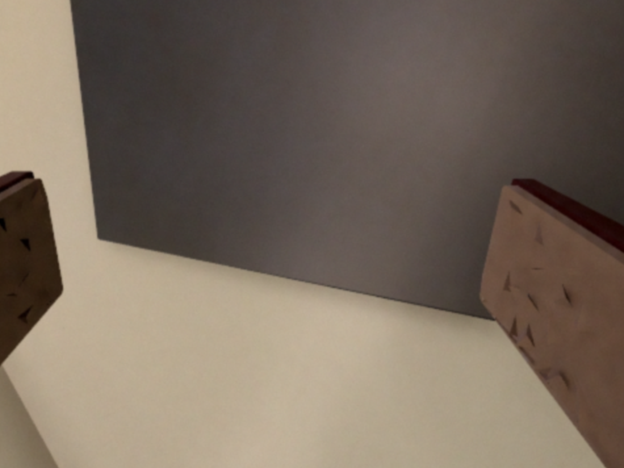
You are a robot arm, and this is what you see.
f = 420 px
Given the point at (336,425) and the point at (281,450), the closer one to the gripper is the point at (336,425).
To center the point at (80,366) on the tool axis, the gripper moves 168 mm left and 228 mm down.
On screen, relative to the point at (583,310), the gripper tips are higher.
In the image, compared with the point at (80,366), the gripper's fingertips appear higher.
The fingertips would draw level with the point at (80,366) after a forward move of 214 mm.
